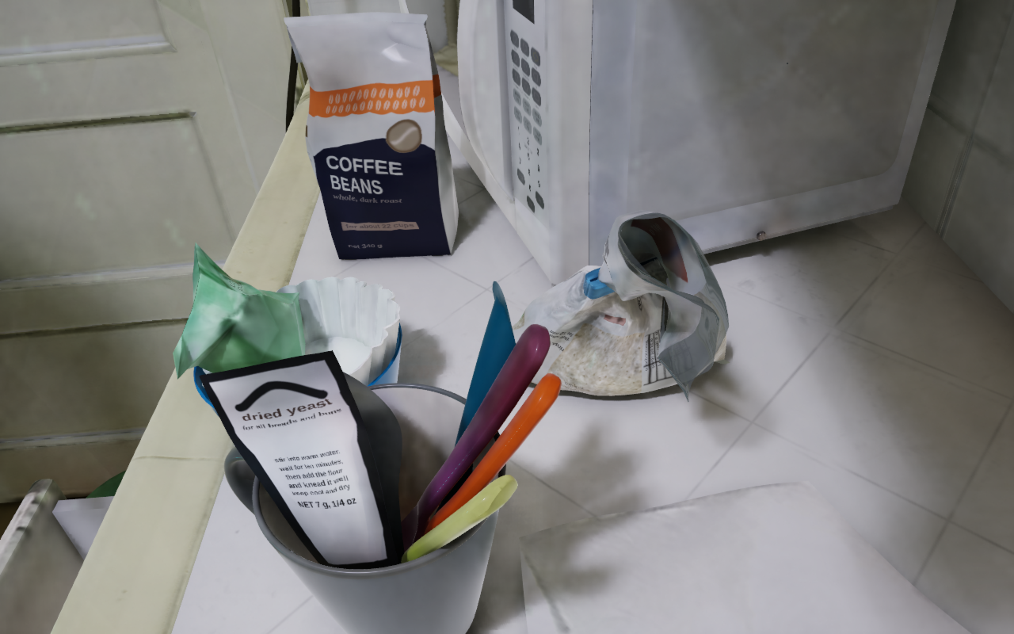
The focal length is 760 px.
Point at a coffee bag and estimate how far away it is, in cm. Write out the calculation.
Pixel: (359, 80)
Opposite edges: (355, 12), (398, 257)
Size in the image = √((398 − 355)² + (257 − 12)²) = 249 px
True size ≈ 18.2 cm
Distance = focal length × true size ÷ size in the image = 760 × 18.2 ÷ 249 = 55.6 cm
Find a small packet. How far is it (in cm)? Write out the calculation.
Pixel: (321, 414)
Opposite edges: (267, 492), (388, 408)
Size in the image = √((388 − 267)² + (492 − 408)²) = 147 px
True size ≈ 5.6 cm
Distance = focal length × true size ÷ size in the image = 760 × 5.6 ÷ 147 = 29.0 cm
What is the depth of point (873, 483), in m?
0.41
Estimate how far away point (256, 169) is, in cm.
103.2
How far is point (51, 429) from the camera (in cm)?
150.8
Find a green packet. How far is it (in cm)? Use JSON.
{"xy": [239, 318], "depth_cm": 41.6}
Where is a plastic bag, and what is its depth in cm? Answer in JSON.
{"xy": [666, 298], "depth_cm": 37.5}
